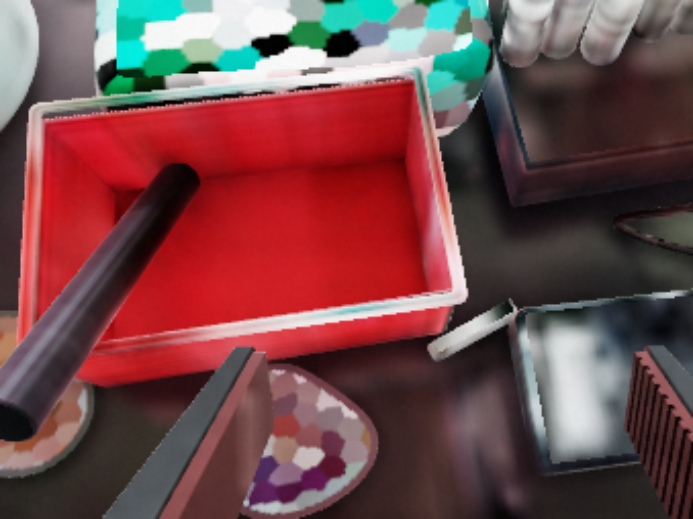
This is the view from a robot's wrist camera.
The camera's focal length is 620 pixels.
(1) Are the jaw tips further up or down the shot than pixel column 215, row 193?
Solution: In the shot, the jaw tips appear further down.
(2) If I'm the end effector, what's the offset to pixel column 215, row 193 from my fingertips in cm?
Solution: Getting the fingertips onto pixel column 215, row 193 requires moving 9.7 centimetres to the left, 1.7 centimetres up and 11.8 centimetres forward.
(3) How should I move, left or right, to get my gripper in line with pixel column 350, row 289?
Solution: Relative to my fingers, pixel column 350, row 289 is on my left.
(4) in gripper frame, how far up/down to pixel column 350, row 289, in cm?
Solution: The TCP, moving up or down in the gripper's frame to center on pixel column 350, row 289, needs to go 1.7 centimetres down.
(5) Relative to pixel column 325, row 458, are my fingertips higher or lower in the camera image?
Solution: The fingertips are higher in the camera image.
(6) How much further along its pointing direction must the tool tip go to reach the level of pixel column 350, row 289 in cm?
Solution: The remaining forward travel before the fingers are even with pixel column 350, row 289 is 9.2 centimetres.
